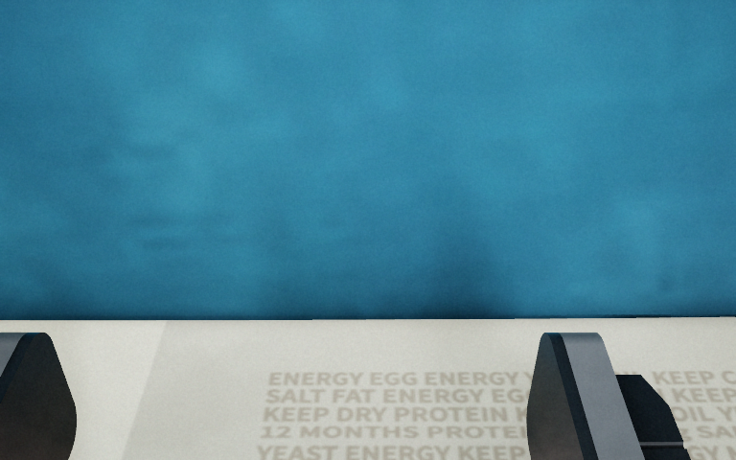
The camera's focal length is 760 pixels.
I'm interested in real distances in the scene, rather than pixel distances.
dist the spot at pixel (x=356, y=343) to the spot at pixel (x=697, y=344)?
About 59 millimetres.
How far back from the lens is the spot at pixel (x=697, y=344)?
About 132 millimetres.
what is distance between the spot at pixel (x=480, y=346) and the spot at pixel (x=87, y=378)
About 67 millimetres.
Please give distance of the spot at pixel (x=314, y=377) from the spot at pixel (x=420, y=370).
About 18 millimetres.
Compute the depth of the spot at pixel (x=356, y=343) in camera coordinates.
About 134 millimetres.
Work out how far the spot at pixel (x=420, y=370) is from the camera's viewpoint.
About 129 millimetres.
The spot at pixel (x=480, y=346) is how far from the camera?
About 133 millimetres.
